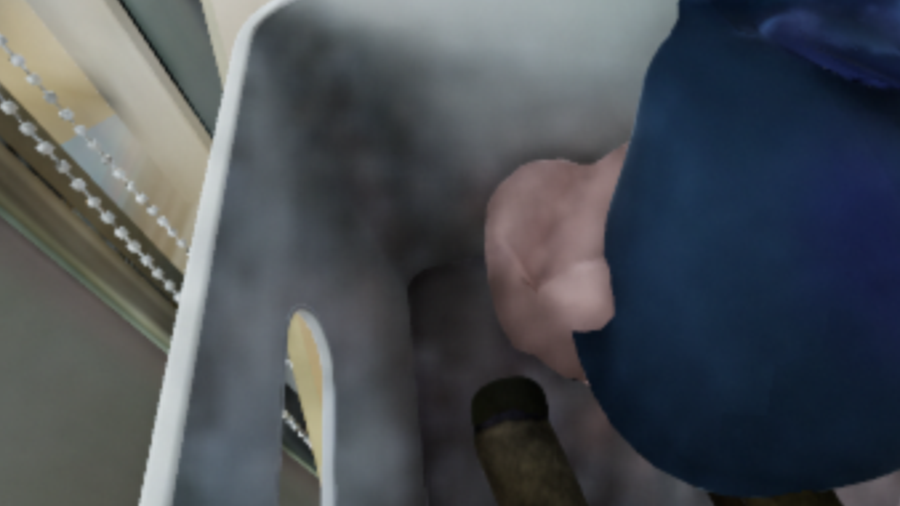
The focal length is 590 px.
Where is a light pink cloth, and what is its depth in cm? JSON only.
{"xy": [555, 283], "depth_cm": 21.0}
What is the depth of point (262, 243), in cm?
14.4
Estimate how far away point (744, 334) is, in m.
0.15
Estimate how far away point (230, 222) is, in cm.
13.1
